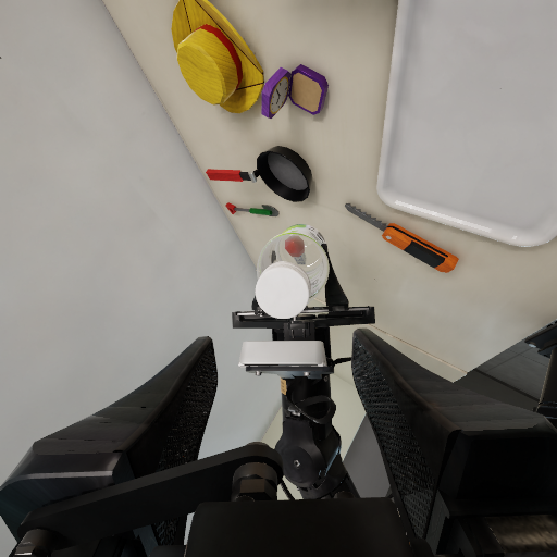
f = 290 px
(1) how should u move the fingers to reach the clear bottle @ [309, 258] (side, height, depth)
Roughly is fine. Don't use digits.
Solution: Right by one inch, up by zero inches and forward by five inches.
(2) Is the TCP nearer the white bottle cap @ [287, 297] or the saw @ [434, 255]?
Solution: The white bottle cap.
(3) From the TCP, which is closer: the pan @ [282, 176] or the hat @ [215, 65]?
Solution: The hat.
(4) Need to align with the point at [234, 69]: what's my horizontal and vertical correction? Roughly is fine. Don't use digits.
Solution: Left by two inches and up by seven inches.
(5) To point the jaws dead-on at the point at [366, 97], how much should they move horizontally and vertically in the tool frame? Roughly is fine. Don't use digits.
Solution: Right by four inches and up by six inches.
